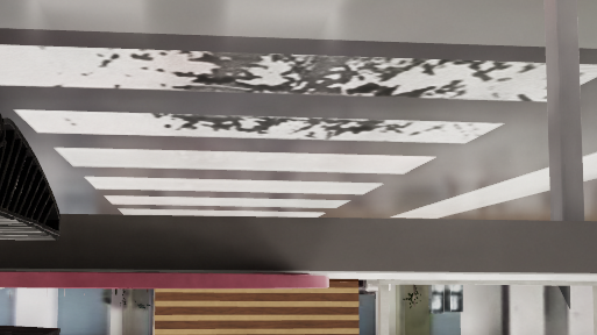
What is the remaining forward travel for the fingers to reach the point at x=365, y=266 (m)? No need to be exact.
0.07

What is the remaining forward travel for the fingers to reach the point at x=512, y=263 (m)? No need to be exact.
0.09

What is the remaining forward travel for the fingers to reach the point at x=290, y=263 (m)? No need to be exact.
0.07

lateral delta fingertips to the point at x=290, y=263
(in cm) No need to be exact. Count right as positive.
9

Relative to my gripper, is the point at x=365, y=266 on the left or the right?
right

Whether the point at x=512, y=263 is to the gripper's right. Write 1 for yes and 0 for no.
1

